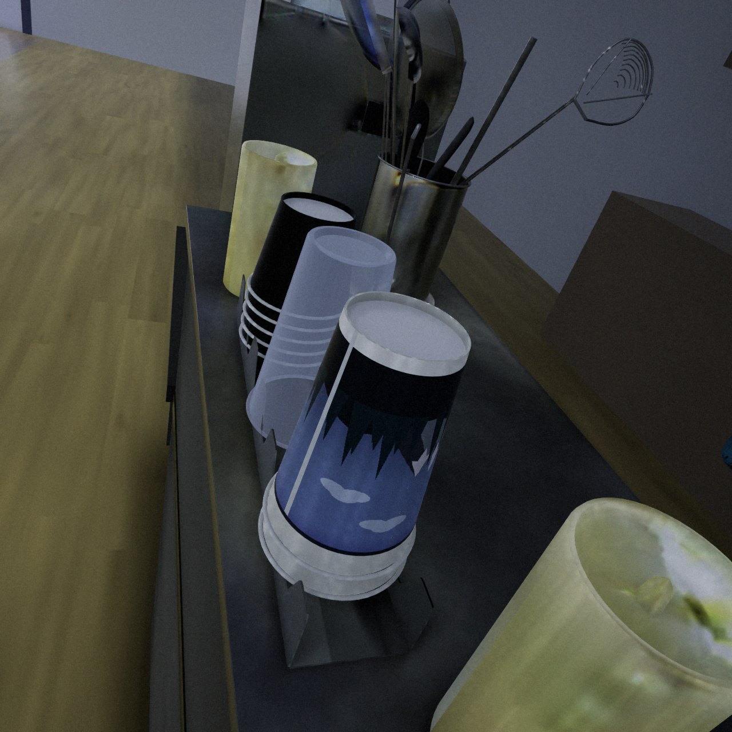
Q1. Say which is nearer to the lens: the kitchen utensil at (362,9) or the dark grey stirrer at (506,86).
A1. kitchen utensil

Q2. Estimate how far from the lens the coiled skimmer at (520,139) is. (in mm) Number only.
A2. 560

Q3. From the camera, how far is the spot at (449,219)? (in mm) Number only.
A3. 586

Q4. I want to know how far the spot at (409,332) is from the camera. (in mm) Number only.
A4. 251

